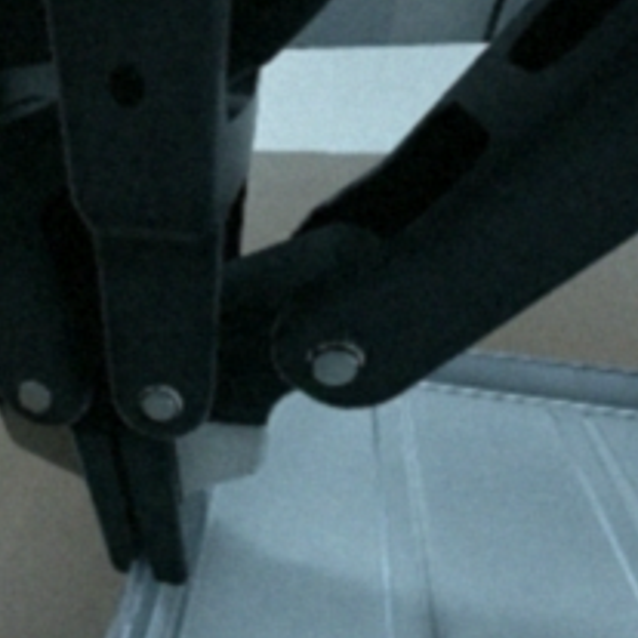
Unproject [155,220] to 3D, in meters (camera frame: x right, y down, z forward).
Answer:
(-0.014, -0.007, 0.039)

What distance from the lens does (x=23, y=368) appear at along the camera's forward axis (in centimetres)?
4.8

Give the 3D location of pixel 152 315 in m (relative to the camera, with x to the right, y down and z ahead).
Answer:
(-0.017, 0.000, 0.047)

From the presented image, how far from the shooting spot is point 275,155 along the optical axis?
49.3 centimetres

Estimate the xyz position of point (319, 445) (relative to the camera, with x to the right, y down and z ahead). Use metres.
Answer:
(-0.002, 0.032, 0.120)

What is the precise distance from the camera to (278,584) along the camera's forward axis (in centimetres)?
8.5

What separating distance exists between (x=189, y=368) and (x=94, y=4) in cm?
3.0

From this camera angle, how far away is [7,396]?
50 millimetres

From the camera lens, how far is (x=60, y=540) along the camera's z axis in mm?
120

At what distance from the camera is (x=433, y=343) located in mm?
50

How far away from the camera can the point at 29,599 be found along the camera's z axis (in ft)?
0.336

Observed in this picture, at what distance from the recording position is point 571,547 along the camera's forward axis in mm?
111

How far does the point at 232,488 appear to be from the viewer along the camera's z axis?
0.102 metres
